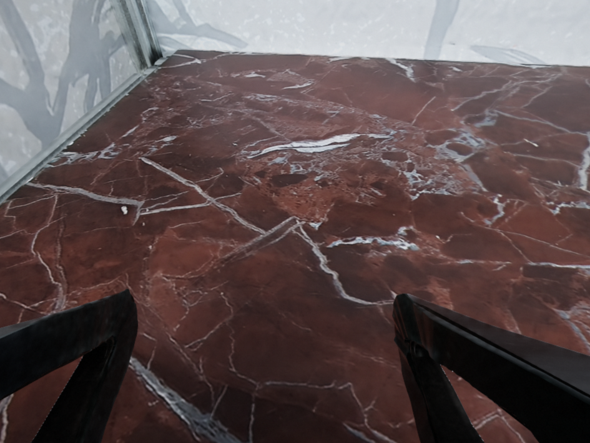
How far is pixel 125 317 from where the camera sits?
96mm

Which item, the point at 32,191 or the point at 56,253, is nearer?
the point at 56,253

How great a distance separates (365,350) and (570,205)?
0.586 ft

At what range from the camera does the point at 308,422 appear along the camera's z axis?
0.482 ft

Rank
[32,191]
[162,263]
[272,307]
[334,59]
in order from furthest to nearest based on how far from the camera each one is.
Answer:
[334,59], [32,191], [162,263], [272,307]

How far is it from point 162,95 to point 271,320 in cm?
29.0

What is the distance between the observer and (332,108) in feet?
1.072

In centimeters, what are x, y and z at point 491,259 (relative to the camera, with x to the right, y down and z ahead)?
(11.6, 2.3, 20.2)

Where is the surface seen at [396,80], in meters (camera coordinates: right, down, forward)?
(0.109, -0.151, 0.361)

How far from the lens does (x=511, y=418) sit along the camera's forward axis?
14.7 cm

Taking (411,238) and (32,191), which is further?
(32,191)

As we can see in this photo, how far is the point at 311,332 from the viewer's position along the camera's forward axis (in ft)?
0.571

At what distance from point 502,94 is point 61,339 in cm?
39.4

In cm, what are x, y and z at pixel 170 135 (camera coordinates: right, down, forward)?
(-11.5, -7.9, 30.4)

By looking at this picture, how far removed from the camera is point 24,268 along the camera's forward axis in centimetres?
20.6

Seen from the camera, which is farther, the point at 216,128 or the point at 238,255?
the point at 216,128

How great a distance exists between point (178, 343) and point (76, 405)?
94 mm

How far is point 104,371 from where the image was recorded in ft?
0.283

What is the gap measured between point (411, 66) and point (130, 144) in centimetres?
31.1

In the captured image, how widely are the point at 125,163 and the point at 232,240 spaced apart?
0.132 metres

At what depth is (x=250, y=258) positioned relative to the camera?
207mm

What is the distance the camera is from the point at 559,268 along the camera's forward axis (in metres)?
0.197

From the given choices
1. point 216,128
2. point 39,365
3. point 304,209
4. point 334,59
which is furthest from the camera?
point 334,59
